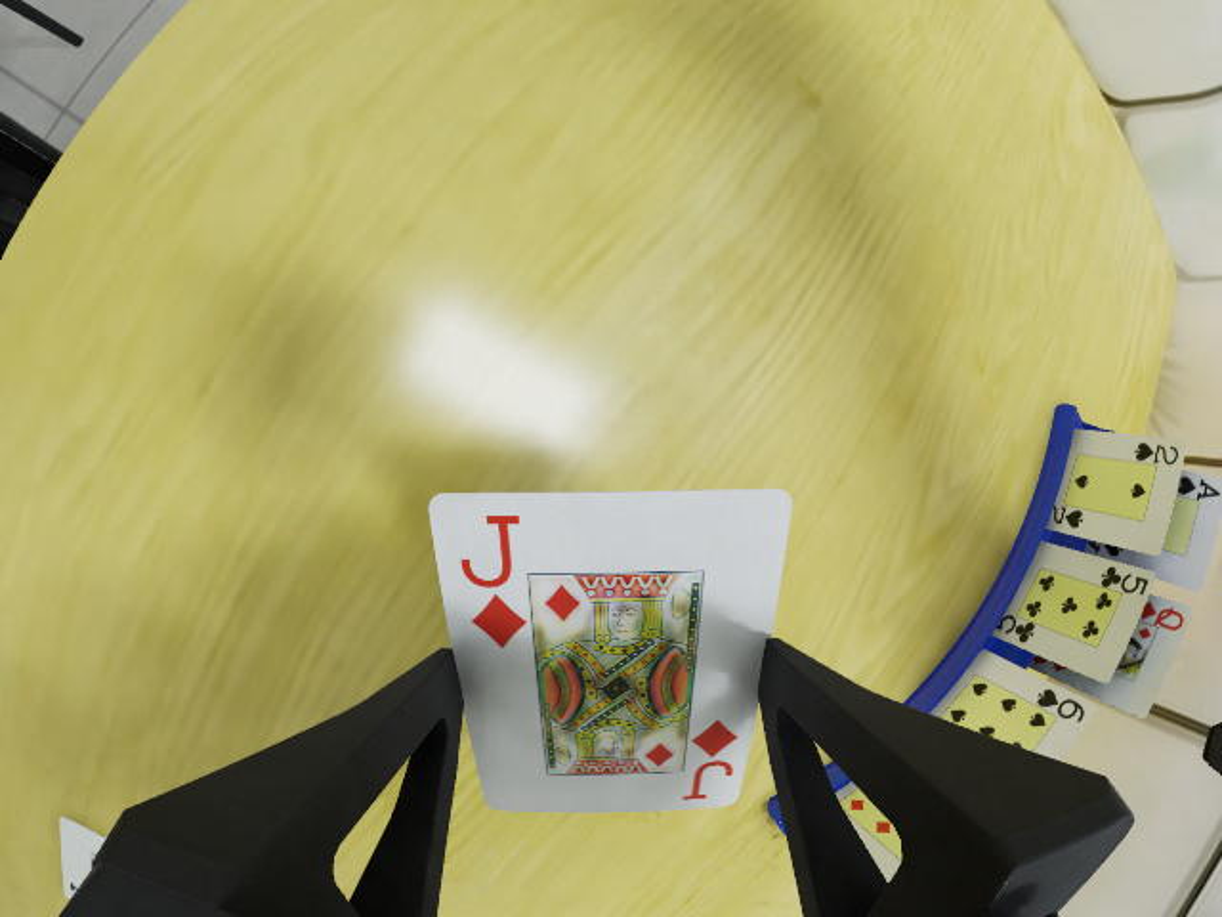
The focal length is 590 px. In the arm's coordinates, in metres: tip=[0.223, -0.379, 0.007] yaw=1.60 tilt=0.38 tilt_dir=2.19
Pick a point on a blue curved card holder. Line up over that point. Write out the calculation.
Blue curved card holder: pixel (984, 621)
Where the gripper would land: (528, 558)
Offset right in the image ≈ 0.242 m
Offset up in the image ≈ -0.075 m
Image right, in the arm's axes = (cos(yaw), sin(yaw)) = (cos(1.60), sin(1.60)) = (-0.029, 1.000)
Image up, in the arm's axes = (-sin(yaw), cos(yaw)) = (-1.000, -0.029)
Move = offset right · image right + offset up · image up = 0.242 · (-0.029, 1.000) + (-0.075) · (-1.000, -0.029) = (0.068, 0.244) m
New position = tip + move = (0.223, -0.379) + (0.068, 0.244) = (0.291, -0.135) m
Length of the move = √(0.068² + 0.244²) = 0.253 m
Lined up already (within 0.02 m)? 0.253 ≥ 0.02, so no
